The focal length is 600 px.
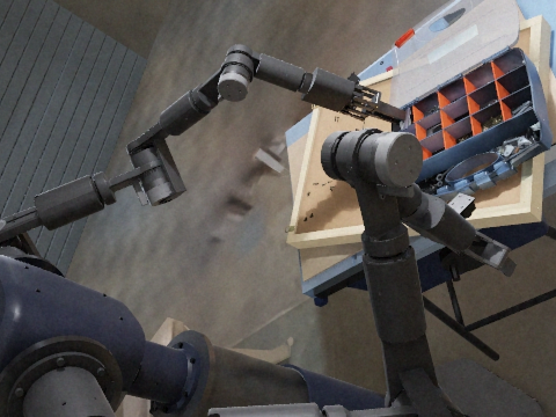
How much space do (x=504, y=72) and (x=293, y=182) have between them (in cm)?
61.0

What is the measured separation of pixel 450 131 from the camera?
1.124 meters

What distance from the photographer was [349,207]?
4.299ft

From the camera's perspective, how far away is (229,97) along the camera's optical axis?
111.0cm

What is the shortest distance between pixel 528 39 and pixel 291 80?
1.502ft

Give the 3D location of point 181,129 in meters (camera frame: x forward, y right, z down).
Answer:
(1.227, -0.198, -0.163)

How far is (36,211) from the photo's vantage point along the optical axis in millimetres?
1282

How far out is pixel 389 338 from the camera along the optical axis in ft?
2.239

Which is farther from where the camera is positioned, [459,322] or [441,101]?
[459,322]

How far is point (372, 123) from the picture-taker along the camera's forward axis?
4.474 ft

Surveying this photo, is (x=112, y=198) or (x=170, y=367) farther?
(x=112, y=198)

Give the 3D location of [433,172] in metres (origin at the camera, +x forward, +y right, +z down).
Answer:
(1.156, 0.302, -0.071)

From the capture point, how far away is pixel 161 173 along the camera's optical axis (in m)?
1.286

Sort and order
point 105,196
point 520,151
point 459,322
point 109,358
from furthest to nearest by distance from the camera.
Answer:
point 459,322
point 105,196
point 520,151
point 109,358

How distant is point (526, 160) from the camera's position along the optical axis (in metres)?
1.023

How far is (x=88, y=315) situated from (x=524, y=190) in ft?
2.435

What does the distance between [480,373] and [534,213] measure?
96.9 cm

